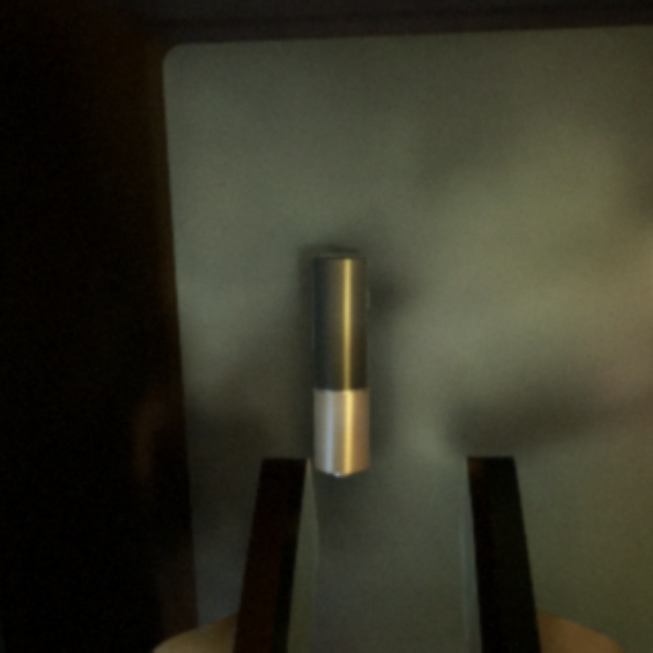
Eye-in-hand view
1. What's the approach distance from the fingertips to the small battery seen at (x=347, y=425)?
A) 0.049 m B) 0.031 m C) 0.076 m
B) 0.031 m
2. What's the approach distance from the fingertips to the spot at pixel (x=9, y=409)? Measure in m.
0.012 m.
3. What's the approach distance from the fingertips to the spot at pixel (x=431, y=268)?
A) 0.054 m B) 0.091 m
A) 0.054 m
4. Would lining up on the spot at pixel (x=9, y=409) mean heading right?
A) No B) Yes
A) No
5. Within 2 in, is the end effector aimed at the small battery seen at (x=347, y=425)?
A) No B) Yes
B) Yes
